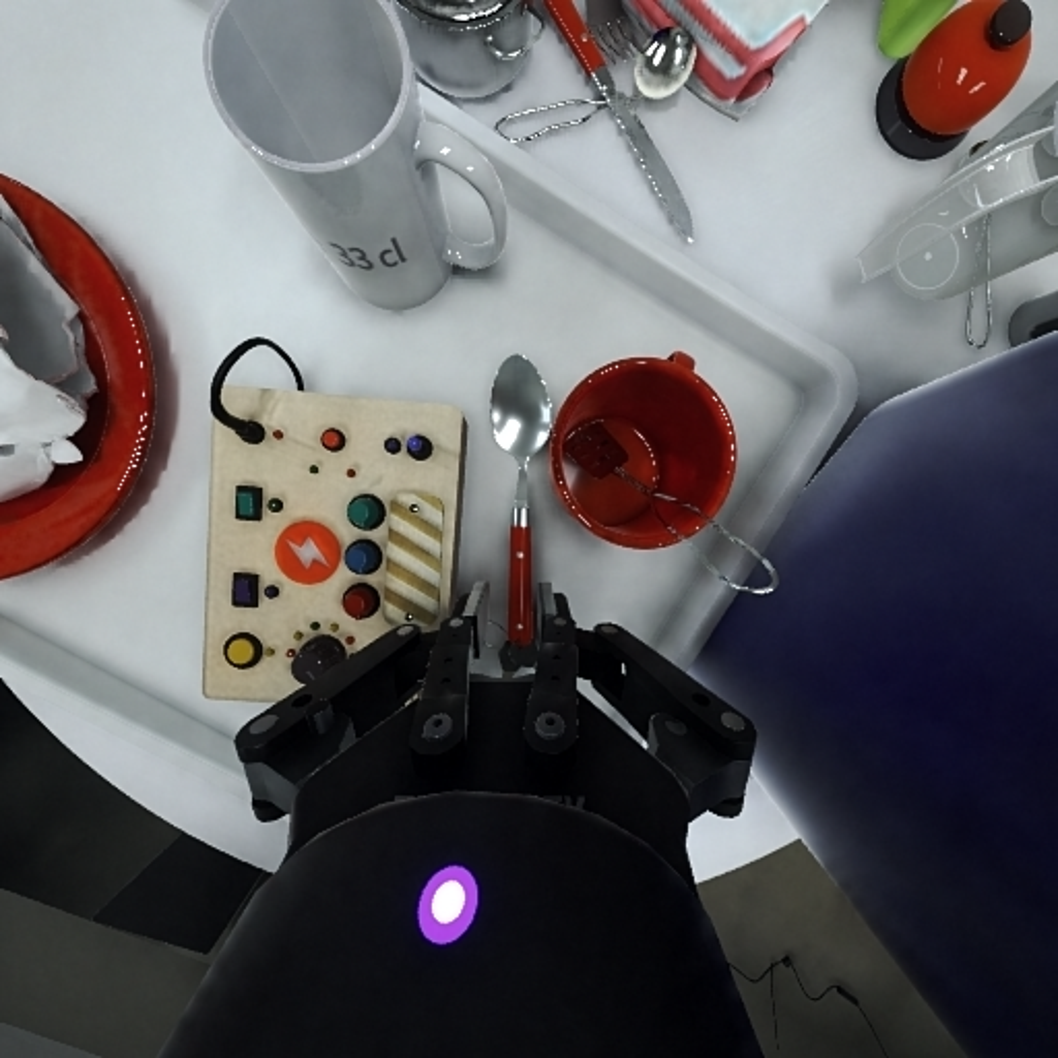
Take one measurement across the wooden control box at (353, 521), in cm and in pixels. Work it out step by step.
True span ≈ 15.3 cm
Edges: (208, 518), (460, 524)
Span in pixels = √((460 − 208)² + (524 − 518)²) = 252 px
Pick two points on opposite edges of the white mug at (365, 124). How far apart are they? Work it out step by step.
True span ≈ 7.5 cm
Edges: (270, 185), (419, 91)
Span in pixels = √((419 − 270)² + (185 − 91)²) = 176 px
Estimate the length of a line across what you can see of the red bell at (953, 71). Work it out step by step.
True span ≈ 6.3 cm
Edges: (921, 39), (991, 109)
Span in pixels = √((991 − 921)² + (109 − 39)²) = 99 px
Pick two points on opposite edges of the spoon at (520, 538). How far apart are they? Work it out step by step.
True span ≈ 19.0 cm
Edges: (520, 355), (520, 644)
Span in pixels = 644 − 355 = 289 px
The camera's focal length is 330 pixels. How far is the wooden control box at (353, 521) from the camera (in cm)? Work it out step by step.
Depth = focal length × true span ÷ span in pixels = 330 × 15.3 ÷ 252 = 20.0 cm
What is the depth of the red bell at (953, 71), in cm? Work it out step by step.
Depth = focal length × true span ÷ span in pixels = 330 × 6.3 ÷ 99 = 21.0 cm
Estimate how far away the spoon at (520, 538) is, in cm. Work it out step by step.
Depth = focal length × true span ÷ span in pixels = 330 × 19.0 ÷ 289 = 21.7 cm
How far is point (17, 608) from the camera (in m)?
0.23
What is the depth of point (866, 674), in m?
0.13
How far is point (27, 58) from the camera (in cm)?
21.5
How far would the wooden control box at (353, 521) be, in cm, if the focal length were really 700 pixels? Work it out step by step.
Depth = focal length × true span ÷ span in pixels = 700 × 15.3 ÷ 252 = 42.5 cm
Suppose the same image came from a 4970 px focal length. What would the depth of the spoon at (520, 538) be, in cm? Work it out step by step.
Depth = focal length × true span ÷ span in pixels = 4970 × 19.0 ÷ 289 = 326.7 cm
